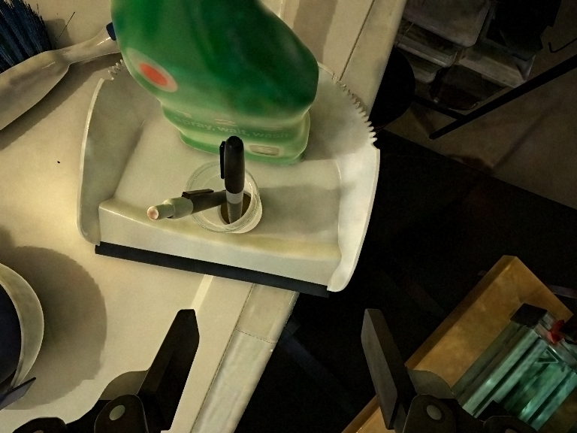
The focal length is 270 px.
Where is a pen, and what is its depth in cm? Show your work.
Location: (186, 200)
Endpoints: (183, 191), (190, 214)
Size in the image = sqrt((190 - 183)^2 + (214 - 191)^2) = 24 px
Physical size ≈ 1.3 cm
Depth = focal length * physical size / size in the image = 270 * 1.3 / 24 = 14.6 cm
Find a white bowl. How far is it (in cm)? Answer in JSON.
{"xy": [31, 310], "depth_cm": 21.3}
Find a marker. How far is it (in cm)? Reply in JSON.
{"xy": [235, 208], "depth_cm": 19.6}
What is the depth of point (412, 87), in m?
0.83
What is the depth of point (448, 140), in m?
1.39
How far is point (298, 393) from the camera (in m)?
1.27
